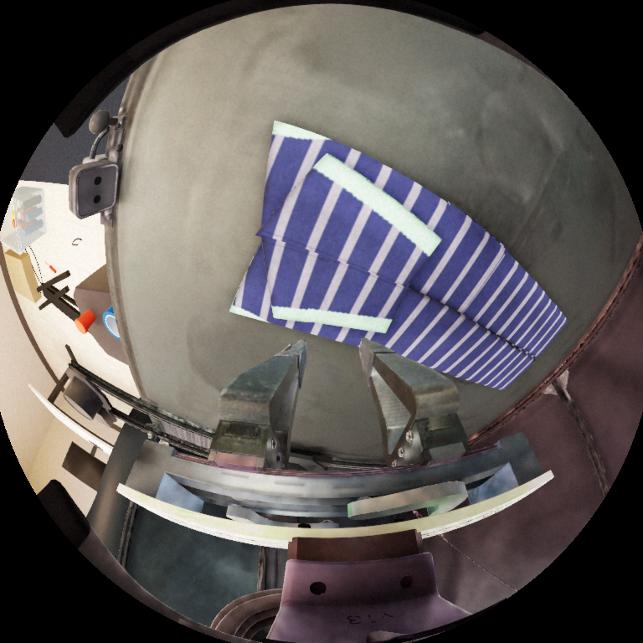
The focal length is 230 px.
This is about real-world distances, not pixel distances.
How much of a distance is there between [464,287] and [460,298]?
0.012 metres

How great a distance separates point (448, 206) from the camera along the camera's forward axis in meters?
0.146

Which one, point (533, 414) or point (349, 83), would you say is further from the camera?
point (533, 414)

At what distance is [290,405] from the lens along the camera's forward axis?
0.114 m

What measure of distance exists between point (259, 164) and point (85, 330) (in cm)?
75.1

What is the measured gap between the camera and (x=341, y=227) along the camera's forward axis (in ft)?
0.515

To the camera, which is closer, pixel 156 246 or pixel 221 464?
pixel 221 464

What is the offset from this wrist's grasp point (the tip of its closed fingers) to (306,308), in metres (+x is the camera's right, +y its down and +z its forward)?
(-0.021, -0.025, 0.053)

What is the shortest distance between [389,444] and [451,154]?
20.3 cm

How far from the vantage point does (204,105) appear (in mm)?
103

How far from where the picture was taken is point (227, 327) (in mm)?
235

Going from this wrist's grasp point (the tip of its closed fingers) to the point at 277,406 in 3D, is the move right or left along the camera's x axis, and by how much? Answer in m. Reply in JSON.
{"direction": "left", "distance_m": 0.025}

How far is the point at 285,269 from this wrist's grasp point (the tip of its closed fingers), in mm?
73

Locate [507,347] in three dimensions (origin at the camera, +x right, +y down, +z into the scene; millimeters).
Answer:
(246, 34, 233)

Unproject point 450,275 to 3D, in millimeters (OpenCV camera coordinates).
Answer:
(116, -42, 181)

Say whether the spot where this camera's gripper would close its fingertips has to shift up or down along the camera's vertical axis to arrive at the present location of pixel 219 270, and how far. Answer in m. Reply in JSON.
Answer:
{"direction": "up", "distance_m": 0.061}

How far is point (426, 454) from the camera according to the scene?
0.198 ft

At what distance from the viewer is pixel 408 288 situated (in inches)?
7.41

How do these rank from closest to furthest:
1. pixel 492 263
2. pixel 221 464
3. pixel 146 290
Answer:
pixel 221 464, pixel 492 263, pixel 146 290

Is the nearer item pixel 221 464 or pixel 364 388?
pixel 221 464

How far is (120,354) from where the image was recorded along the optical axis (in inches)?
23.04

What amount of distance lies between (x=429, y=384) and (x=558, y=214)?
264mm

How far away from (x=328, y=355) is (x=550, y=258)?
11.63 inches

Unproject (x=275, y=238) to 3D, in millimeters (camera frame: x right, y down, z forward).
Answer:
(-34, -63, 163)

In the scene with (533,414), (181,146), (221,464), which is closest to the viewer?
(221,464)

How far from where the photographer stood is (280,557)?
0.249m

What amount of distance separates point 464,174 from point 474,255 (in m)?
0.072
